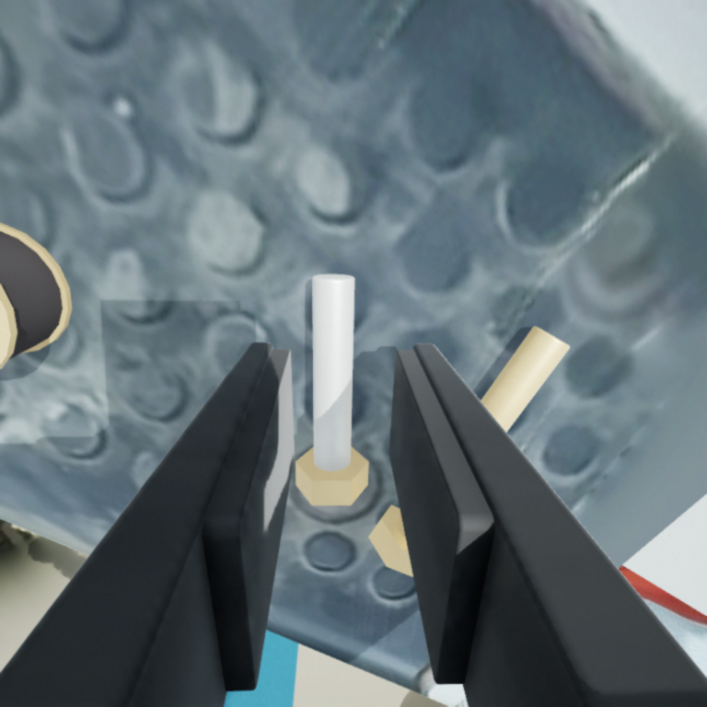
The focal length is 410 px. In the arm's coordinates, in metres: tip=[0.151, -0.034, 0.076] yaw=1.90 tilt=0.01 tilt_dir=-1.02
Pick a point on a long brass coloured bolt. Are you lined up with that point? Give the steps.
Long brass coloured bolt: pixel (538, 367)
Going straight down, the gripper lands at: (342, 392)
Error right in the picture ≈ 0.039 m
Error up in the picture ≈ 0.005 m
Picture right, in the arm's axes = (cos(yaw), sin(yaw)) = (cos(1.90), sin(1.90)) = (-0.323, 0.946)
Picture up, in the arm's axes = (-sin(yaw), cos(yaw)) = (-0.946, -0.323)
Move = error right × picture right + error up × picture up = 0.039 × (-0.323, 0.946) + 0.005 × (-0.946, -0.323) = (-0.017, 0.035) m
New position = tip + move = (0.151, -0.034) + (-0.017, 0.035) = (0.134, 0.001) m
Length of the move = √((-0.017)² + 0.035²) = 0.039 m
Lined up (within 0.02 m)? 0.039 ≥ 0.02, so no
